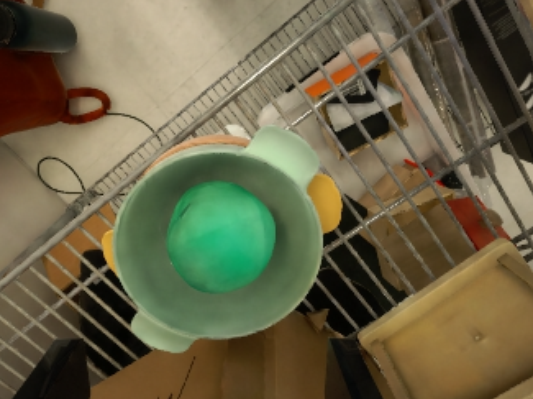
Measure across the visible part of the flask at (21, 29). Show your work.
Actual span: about 8.8 cm
Opposite edges: (20, 50), (23, 3)
Apparent span = sqrt((23 - 20)^2 + (50 - 3)^2) = 47 px
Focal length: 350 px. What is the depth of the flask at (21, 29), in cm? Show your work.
Distance from the camera = focal length * actual span / apparent span = 350 * 8.8 / 47 = 65.5 cm
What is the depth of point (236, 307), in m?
0.240
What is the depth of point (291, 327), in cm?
29.0
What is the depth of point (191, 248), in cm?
18.9
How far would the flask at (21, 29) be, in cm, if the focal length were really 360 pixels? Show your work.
Distance from the camera = focal length * actual span / apparent span = 360 * 8.8 / 47 = 67.4 cm
